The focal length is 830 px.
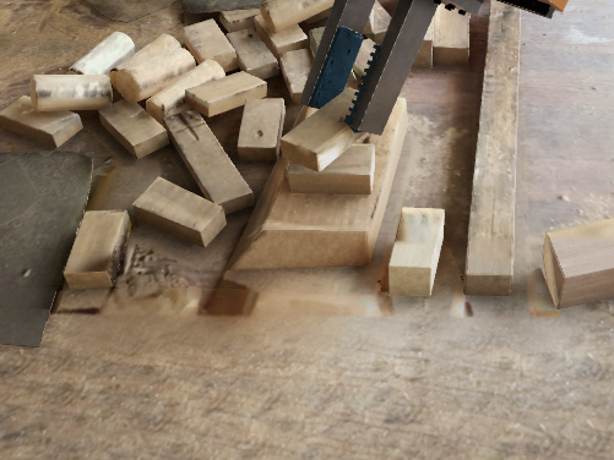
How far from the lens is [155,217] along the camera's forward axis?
0.448 metres

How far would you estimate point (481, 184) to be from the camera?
43.6 cm

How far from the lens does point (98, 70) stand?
1.774ft

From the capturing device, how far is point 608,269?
379mm

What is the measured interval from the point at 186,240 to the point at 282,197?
57 mm

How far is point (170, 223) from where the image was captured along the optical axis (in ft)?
1.454

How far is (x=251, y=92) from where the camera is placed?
1.709 ft

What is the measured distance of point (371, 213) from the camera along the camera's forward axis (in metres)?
0.425

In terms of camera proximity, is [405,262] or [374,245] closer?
[405,262]

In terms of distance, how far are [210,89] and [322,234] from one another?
145mm

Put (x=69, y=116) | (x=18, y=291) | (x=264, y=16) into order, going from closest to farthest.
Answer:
1. (x=18, y=291)
2. (x=69, y=116)
3. (x=264, y=16)

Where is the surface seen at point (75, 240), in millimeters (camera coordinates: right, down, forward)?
(-121, 5, 437)

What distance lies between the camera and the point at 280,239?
0.423 m

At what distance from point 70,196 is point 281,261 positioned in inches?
5.45

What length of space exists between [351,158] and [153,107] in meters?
0.144

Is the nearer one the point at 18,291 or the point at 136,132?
the point at 18,291

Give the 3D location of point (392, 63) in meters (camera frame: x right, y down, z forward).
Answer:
(0.041, -0.080, 0.397)
